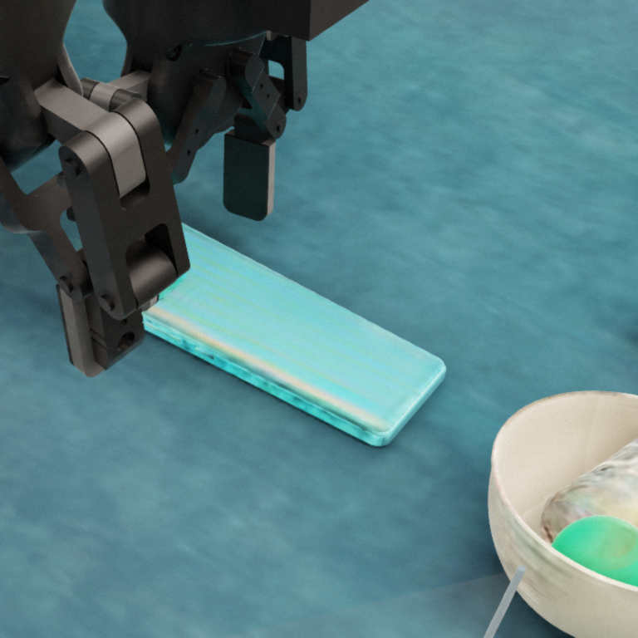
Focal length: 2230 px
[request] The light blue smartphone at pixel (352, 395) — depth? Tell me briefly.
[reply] Depth: 36.0 in.
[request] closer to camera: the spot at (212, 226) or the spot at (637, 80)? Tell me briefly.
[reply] The spot at (212, 226) sits closer.
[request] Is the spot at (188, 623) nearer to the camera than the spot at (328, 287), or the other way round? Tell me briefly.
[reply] The spot at (188, 623) sits closer.
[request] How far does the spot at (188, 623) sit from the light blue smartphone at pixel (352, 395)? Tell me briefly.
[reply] Looks like 5.9 in.
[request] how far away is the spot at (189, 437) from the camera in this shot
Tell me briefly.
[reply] The camera is 34.9 in from the spot at (189, 437).
